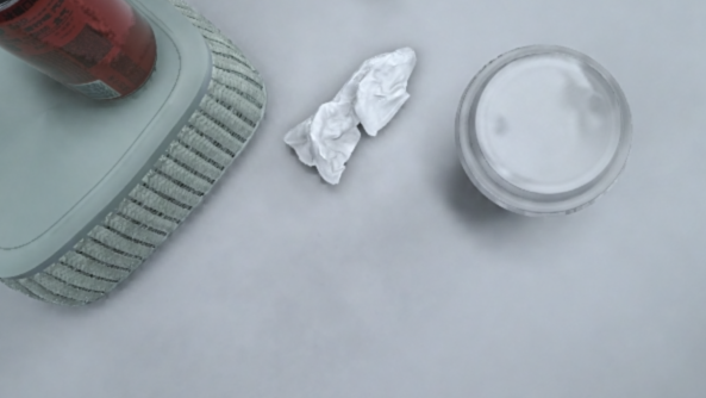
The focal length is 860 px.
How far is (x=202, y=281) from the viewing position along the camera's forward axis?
577 mm

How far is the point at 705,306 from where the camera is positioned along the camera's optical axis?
0.546 meters

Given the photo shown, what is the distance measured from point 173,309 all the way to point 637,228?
0.309 meters

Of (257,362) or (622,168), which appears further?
(257,362)

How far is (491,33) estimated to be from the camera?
1.903ft

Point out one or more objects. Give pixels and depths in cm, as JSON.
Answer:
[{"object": "green basket", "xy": [27, 191], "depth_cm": 48.6}, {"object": "red drink can", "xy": [107, 38], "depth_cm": 41.6}, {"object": "crumpled white tissue", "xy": [339, 120], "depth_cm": 56.4}, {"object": "white cup", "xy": [564, 151], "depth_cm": 43.7}]

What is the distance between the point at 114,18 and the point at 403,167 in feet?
0.744

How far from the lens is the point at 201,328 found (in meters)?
0.573

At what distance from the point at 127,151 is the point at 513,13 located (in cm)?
27.2

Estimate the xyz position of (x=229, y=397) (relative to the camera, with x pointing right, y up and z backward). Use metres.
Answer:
(-0.081, -0.130, -0.566)

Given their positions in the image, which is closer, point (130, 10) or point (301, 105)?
point (130, 10)

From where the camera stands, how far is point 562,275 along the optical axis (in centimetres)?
55.6

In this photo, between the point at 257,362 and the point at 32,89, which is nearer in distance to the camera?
the point at 32,89

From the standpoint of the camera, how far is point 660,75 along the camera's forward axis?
0.567 metres

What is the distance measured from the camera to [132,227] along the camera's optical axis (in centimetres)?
51.2

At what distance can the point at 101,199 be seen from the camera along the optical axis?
1.578 ft

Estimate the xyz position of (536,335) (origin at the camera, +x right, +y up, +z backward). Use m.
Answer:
(0.117, -0.087, -0.553)

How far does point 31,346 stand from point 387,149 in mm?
275
